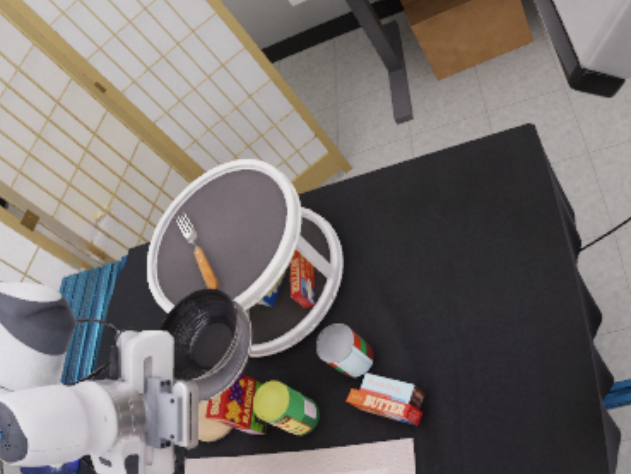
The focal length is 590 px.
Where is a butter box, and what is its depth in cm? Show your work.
Location: (397, 409)
Opposite edges: (348, 396), (420, 417)
Apparent span = sqrt((420 - 348)^2 + (417 - 396)^2) = 75 px
Physical span: about 11.1 cm
Depth = focal length * physical span / apparent span = 590 * 11.1 / 75 = 87.3 cm
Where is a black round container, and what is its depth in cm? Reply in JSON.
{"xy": [214, 317], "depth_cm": 84.6}
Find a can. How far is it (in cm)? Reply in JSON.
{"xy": [342, 344], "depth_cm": 87.3}
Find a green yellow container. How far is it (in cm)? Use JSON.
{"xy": [283, 409], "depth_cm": 84.4}
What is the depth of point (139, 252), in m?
1.372
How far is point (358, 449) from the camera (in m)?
0.851
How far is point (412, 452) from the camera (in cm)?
80.4
